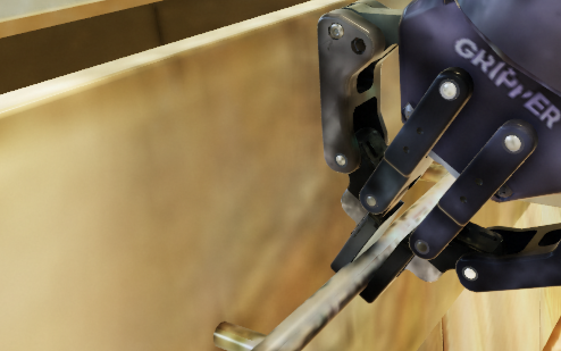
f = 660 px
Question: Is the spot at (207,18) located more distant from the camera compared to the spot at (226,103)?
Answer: yes

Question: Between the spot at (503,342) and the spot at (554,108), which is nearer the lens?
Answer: the spot at (554,108)

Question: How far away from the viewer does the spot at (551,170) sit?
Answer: 199 mm

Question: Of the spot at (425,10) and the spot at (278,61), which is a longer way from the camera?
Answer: the spot at (278,61)

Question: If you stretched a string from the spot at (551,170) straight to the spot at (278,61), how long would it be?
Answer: 105 mm

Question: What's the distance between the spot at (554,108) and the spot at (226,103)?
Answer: 106 mm

